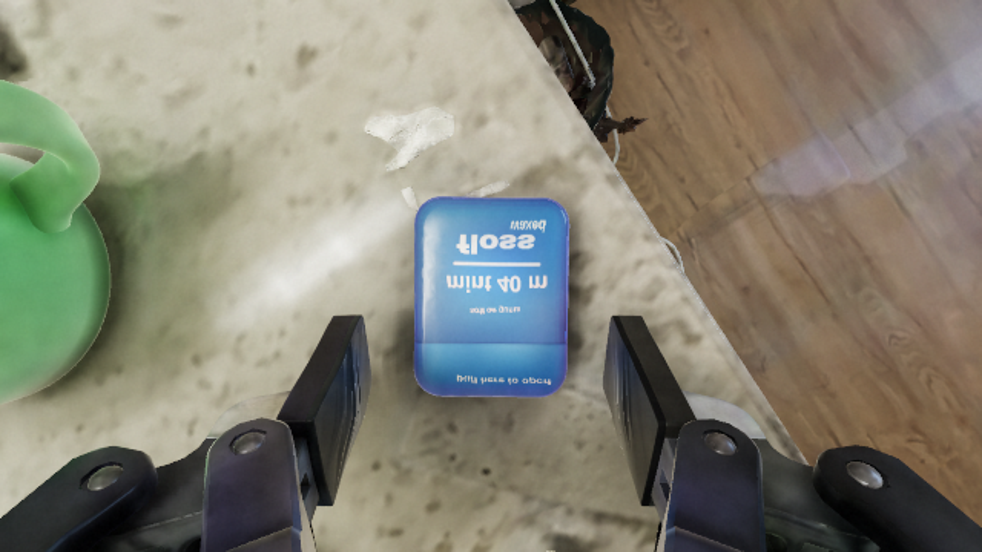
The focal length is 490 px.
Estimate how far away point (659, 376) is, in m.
0.094
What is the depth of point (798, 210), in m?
0.990
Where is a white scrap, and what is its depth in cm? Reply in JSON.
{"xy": [428, 121], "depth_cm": 13.6}
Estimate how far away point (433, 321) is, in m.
0.123
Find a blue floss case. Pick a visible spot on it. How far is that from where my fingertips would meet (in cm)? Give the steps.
Where the fingertips would meet: pixel (487, 338), depth ≈ 12.6 cm
Blue floss case: pixel (502, 252), depth ≈ 12.3 cm
Ahead = object depth − fingertip depth = 12.3 − 12.6 = -0.3 cm
Right of the fingertips ≈ 0.4 cm
Down from the fingertips ≈ -2.2 cm
Total distance = √(ahead² + right² + down²) = √((-0.3)² + 0.4² + (-2.2)²) = 2.3 cm
